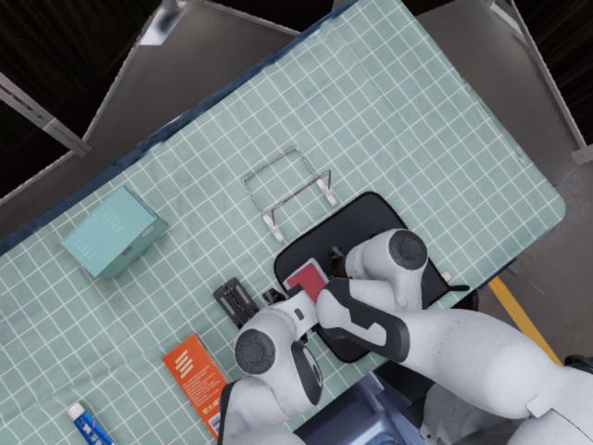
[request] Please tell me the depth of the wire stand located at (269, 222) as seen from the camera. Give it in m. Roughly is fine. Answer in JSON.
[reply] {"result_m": 1.3}
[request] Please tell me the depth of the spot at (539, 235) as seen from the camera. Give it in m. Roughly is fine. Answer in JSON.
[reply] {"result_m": 1.4}
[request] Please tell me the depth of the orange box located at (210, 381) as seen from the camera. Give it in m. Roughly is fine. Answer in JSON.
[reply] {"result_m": 1.2}
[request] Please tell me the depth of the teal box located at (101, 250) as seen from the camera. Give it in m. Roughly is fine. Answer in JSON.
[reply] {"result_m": 1.1}
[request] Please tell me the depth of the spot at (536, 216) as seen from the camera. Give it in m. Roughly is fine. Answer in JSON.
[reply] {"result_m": 1.4}
